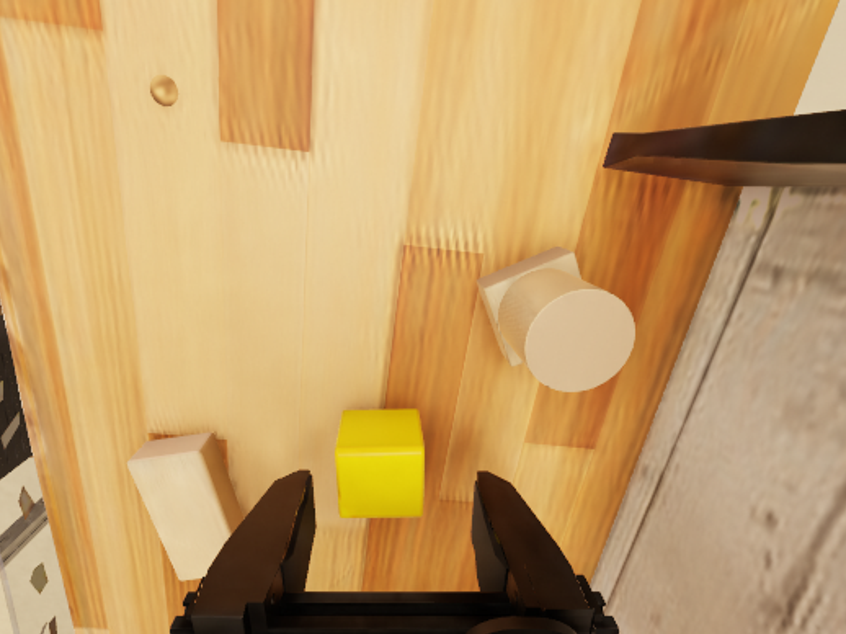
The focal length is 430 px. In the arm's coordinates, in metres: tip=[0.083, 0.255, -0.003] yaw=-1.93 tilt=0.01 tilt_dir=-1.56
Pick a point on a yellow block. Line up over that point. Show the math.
Yellow block: at (389, 474)
Where the gripper would land: (392, 481)
Gap right in the image ≈ -0.001 m
Gap up in the image ≈ 0.003 m
Image right, in the arm's axes = (cos(yaw), sin(yaw)) = (cos(-1.93), sin(-1.93)) = (-0.352, -0.936)
Image up, in the arm's axes = (-sin(yaw), cos(yaw)) = (0.936, -0.352)
Move = gap right × image right + gap up × image up = -0.001 × (-0.352, -0.936) + 0.003 × (0.936, -0.352) = (0.003, 0.000) m
New position = tip + move = (0.083, 0.255) + (0.003, 0.000) = (0.086, 0.255) m
Length of the move = √(0.003² + 0.000²) = 0.003 m
Already lined up (within 0.02 m)? 0.003 < 0.02, so yes
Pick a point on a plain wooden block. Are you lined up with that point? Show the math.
Plain wooden block: at (187, 505)
Where the gripper would land: (392, 481)
Gap right in the image ≈ -0.079 m
Gap up in the image ≈ -0.022 m
Image right, in the arm's axes = (cos(yaw), sin(yaw)) = (cos(-1.93), sin(-1.93)) = (-0.352, -0.936)
Image up, in the arm's axes = (-sin(yaw), cos(yaw)) = (0.936, -0.352)
Move = gap right × image right + gap up × image up = -0.079 × (-0.352, -0.936) + (-0.022) × (0.936, -0.352) = (0.007, 0.082) m
New position = tip + move = (0.083, 0.255) + (0.007, 0.082) = (0.090, 0.337) m
Length of the move = √(0.007² + 0.082²) = 0.082 m
Lined up (within 0.02 m)? 0.082 ≥ 0.02, so no
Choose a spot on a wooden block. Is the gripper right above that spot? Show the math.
Wooden block: at (498, 281)
Where the gripper would land: (392, 481)
Gap right in the image ≈ 0.034 m
Gap up in the image ≈ 0.065 m
Image right, in the arm's axes = (cos(yaw), sin(yaw)) = (cos(-1.93), sin(-1.93)) = (-0.352, -0.936)
Image up, in the arm's axes = (-sin(yaw), cos(yaw)) = (0.936, -0.352)
Move = gap right × image right + gap up × image up = 0.034 × (-0.352, -0.936) + 0.065 × (0.936, -0.352) = (0.049, -0.055) m
New position = tip + move = (0.083, 0.255) + (0.049, -0.055) = (0.132, 0.200) m
Length of the move = √(0.049² + (-0.055)²) = 0.074 m
Lined up (within 0.02 m)? 0.074 ≥ 0.02, so no
